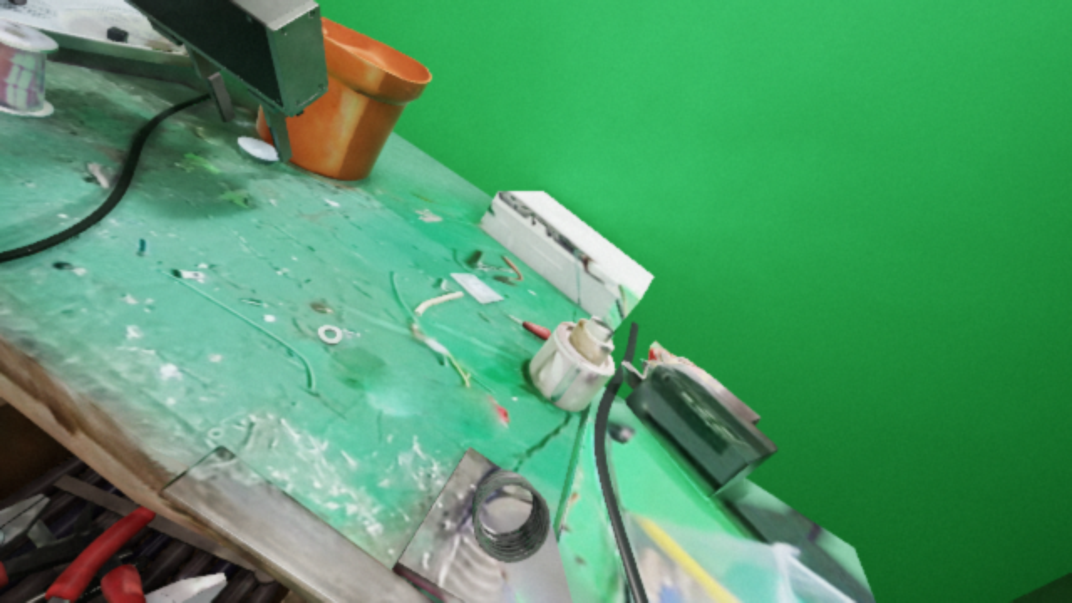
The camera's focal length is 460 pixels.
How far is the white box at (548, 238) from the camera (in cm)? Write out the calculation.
True span ~ 24.0 cm
Edges: (495, 197), (634, 305)
Apparent span = sqrt((634 - 495)**2 + (305 - 197)**2) = 176 px
Depth = focal length * true span / apparent span = 460 * 24.0 / 176 = 62.7 cm
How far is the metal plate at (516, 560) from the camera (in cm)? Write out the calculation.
True span ~ 9.9 cm
Edges: (430, 506), (570, 594)
Apparent span = sqrt((570 - 430)**2 + (594 - 506)**2) = 165 px
Depth = focal length * true span / apparent span = 460 * 9.9 / 165 = 27.6 cm
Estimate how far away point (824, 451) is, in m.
0.901
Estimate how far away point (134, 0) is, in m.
0.351
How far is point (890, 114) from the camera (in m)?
0.661
